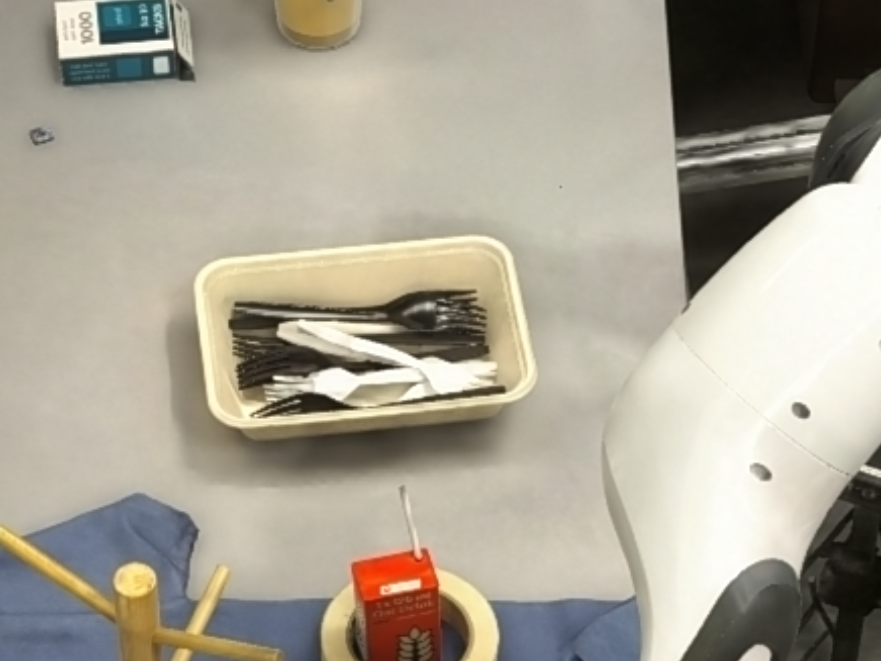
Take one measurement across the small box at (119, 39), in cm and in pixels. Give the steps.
Real size ≈ 9.8 cm
Edges: (58, 44), (189, 34)
Size in pixels = sqrt((189 - 58)^2 + (44 - 34)^2) = 131 px
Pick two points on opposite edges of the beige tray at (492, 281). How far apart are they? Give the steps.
Real size ≈ 22.1 cm
Edges: (202, 353), (527, 322)
Size in pixels = sqrt((527 - 202)^2 + (353 - 322)^2) = 326 px
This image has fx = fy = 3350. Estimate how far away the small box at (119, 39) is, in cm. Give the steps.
Distance = focal length * real size / size in pixels = 3350 * 9.8 / 131 = 250.6 cm
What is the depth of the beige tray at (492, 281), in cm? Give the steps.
Distance = focal length * real size / size in pixels = 3350 * 22.1 / 326 = 227.1 cm
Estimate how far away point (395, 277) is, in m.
2.326
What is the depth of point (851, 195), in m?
1.512
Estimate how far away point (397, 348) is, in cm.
232.1
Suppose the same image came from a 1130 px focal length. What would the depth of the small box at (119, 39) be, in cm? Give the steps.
Distance = focal length * real size / size in pixels = 1130 * 9.8 / 131 = 84.5 cm
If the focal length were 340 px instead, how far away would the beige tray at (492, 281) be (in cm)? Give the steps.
Distance = focal length * real size / size in pixels = 340 * 22.1 / 326 = 23.0 cm
